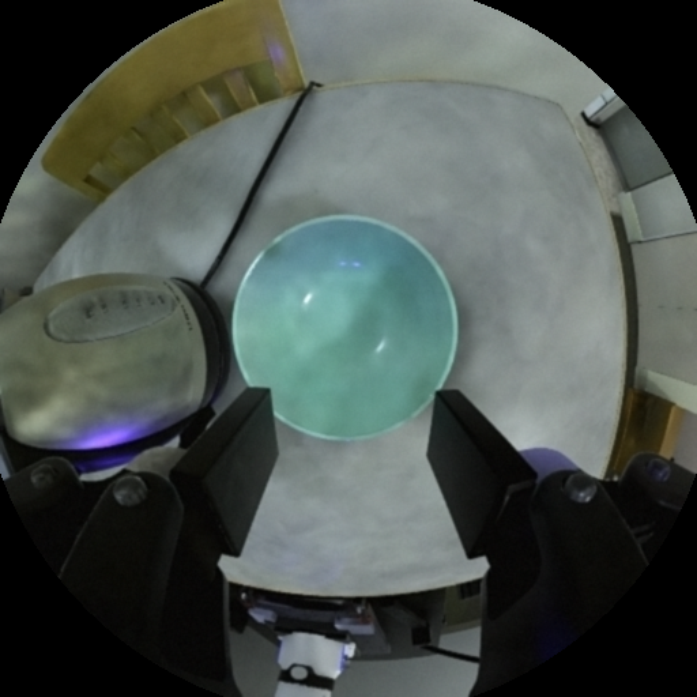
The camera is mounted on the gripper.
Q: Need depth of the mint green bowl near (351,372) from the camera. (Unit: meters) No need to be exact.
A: approximately 0.22m
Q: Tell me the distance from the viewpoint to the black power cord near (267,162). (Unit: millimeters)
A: approximately 200mm
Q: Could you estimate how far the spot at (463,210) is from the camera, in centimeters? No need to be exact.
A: approximately 20cm
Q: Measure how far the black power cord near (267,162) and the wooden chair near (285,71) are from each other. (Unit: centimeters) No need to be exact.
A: approximately 15cm
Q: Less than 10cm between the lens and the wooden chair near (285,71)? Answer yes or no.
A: no
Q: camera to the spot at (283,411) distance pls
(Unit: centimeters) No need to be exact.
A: approximately 17cm
